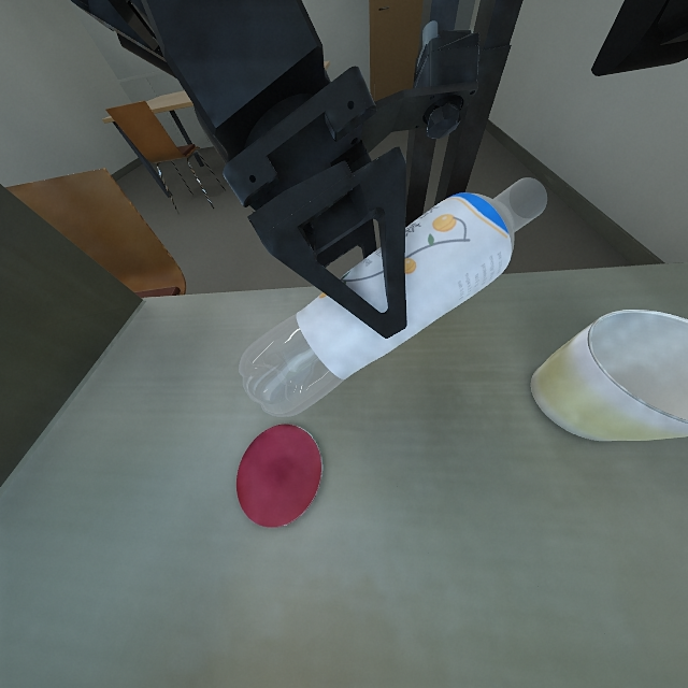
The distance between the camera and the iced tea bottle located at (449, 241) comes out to 110 mm.
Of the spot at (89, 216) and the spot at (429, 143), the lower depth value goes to the spot at (429, 143).
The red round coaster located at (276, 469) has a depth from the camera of 214 mm.
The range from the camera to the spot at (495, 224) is 108 mm.
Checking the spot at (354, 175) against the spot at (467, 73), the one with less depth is the spot at (354, 175).
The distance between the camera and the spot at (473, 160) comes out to 465 mm.
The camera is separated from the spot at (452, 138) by 472 mm.
